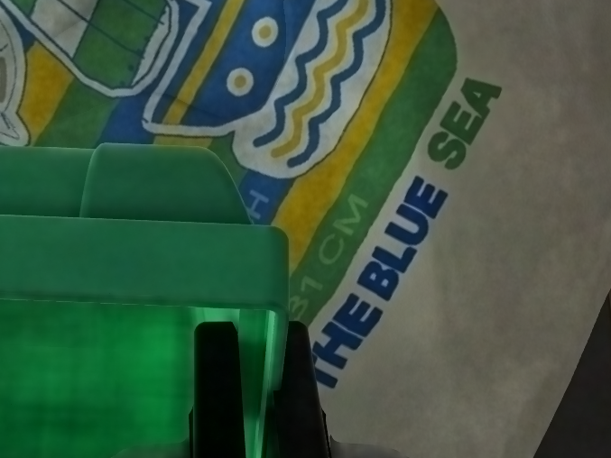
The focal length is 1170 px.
Q: Is point (129, 218) more in the foreground than point (455, 187)?
A: Yes
Q: In this image, is point (565, 387) over 18 centimeters away from the camera?
A: Yes
Q: How far into the scene is point (411, 316), counting from the camera?
A: ~31.0 centimeters
Q: What's the range from the camera to point (505, 38)?
A: ~31.8 centimeters
Q: Work out how far point (593, 58) is from the camera's viewpoint.
A: ~33.7 centimeters
Q: Tell me the distance from the camera to point (536, 101).
A: ~32.0 centimeters
Q: how far apart point (129, 218) and point (536, 101)
A: ~18.9 centimeters
